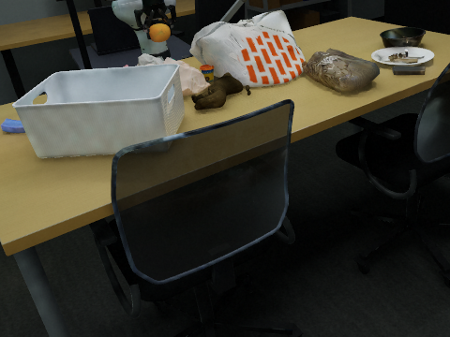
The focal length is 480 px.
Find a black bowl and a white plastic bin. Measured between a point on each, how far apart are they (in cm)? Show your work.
Black bowl: at (406, 40), depth ≈ 188.8 cm
White plastic bin: at (112, 109), depth ≈ 120.7 cm
Gap across the image ≈ 96.3 cm
Depth gap = 188.8 − 120.7 = 68.1 cm
Total distance = √(gap across the image² + depth gap²) = √(96.3² + 68.1²) = 117.9 cm
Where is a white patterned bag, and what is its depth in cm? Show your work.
Position in the image: (255, 62)
Edges: (201, 62), (296, 43)
Size in pixels = √((296 − 201)² + (62 − 43)²) = 97 px
Real size ≈ 36.4 cm
Distance = focal length × real size ÷ size in pixels = 480 × 36.4 ÷ 97 = 180.1 cm
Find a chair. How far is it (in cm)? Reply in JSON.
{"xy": [201, 214], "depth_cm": 120.8}
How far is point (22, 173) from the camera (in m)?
1.23
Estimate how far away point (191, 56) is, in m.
2.11
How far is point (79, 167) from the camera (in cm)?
124.4
